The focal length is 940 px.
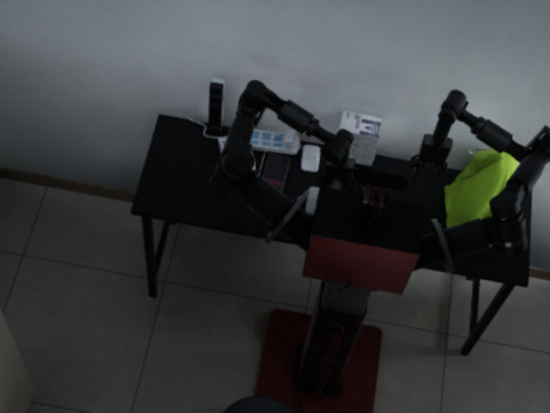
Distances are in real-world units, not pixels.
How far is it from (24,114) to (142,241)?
73.6cm

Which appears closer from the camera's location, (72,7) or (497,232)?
(497,232)

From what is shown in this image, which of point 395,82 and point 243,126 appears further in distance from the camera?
point 395,82

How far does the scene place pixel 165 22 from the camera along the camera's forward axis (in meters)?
3.092

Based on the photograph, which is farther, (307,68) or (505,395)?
(505,395)

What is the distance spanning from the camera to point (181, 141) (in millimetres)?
3432

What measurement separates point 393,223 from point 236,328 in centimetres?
135.1

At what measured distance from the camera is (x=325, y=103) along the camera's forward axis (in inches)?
130.43

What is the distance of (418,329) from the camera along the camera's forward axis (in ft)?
12.915

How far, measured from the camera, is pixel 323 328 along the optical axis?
10.555 feet

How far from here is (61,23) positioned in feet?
10.471

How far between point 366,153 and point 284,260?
849 millimetres

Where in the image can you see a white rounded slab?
(311, 165)

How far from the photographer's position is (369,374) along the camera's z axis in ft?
12.406

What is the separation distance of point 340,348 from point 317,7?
1198 millimetres

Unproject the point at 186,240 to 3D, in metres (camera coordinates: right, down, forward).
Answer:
(-0.380, 0.145, 4.067)

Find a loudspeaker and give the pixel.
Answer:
(213, 121)

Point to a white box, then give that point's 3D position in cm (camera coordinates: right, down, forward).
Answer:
(355,123), at (28.3, -29.1, 330.3)

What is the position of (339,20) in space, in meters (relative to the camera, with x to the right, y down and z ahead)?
(0.202, -0.580, 2.937)

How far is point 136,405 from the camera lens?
12.106 feet
